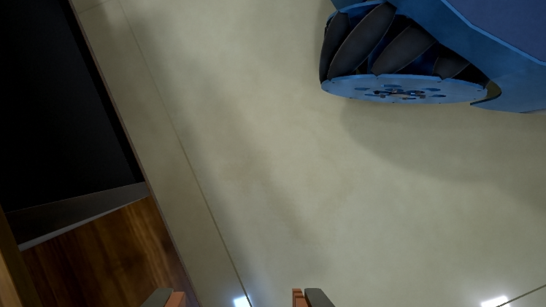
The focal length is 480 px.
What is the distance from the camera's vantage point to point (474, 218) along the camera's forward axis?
67.6 cm

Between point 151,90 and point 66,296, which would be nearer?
point 66,296

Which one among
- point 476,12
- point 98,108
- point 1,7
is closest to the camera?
point 1,7

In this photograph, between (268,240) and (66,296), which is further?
(268,240)

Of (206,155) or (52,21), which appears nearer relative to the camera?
(52,21)

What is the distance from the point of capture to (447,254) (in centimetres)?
67.4

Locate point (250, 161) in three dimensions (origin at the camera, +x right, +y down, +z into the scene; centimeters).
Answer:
(-3.2, 1.1, 66.0)

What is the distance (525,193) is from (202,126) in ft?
1.482

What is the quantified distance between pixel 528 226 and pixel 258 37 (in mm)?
452

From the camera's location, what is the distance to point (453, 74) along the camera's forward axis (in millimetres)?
482

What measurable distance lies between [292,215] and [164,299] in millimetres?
560

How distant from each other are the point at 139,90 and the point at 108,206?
303mm

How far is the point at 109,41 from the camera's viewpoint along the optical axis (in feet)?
2.135

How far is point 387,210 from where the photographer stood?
67.0 cm

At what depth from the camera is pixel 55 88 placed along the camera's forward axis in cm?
40.5

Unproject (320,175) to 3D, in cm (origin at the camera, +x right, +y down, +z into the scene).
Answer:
(6.5, 3.0, 66.5)

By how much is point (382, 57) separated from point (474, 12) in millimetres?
99

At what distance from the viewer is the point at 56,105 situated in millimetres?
391

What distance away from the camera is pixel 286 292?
0.661m

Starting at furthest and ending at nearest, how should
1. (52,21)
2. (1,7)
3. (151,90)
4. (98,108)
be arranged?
(151,90)
(98,108)
(52,21)
(1,7)

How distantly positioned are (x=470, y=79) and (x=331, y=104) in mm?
197

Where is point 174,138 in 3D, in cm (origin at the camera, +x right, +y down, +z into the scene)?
(-13.6, -2.1, 65.4)

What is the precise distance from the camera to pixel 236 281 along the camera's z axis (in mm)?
657
